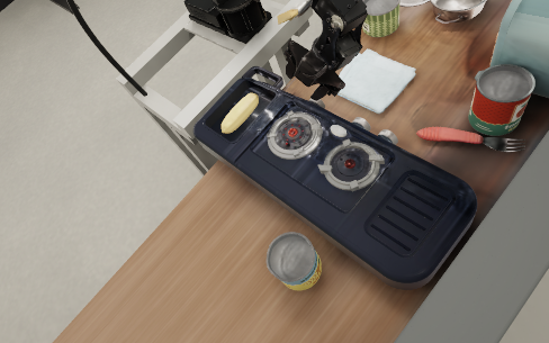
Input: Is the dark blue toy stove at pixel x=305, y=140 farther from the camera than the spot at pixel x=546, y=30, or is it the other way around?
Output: dark blue toy stove at pixel x=305, y=140
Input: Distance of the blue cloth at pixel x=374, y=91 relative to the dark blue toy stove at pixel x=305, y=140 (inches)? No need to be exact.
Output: 6
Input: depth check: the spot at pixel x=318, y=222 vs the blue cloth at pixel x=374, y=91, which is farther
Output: blue cloth at pixel x=374, y=91
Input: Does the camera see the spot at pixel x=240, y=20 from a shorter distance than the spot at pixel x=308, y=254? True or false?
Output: False
